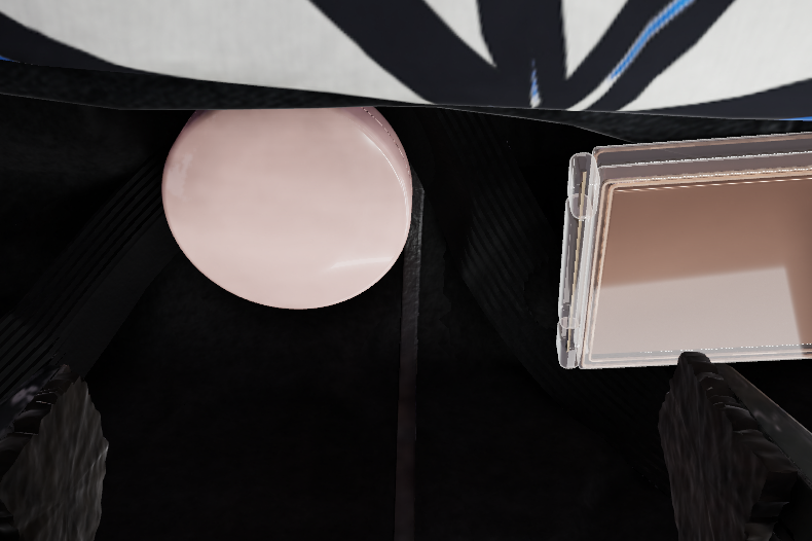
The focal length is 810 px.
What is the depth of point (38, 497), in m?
0.091
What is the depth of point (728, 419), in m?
0.092
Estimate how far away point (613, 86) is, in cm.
10.6
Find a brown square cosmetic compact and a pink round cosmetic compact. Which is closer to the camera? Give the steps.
Brown square cosmetic compact: pixel (727, 246), depth ≈ 16.2 cm
Pink round cosmetic compact: pixel (240, 214), depth ≈ 18.6 cm
Compare the depths: 16.2 < 18.6
Closer to the camera: brown square cosmetic compact
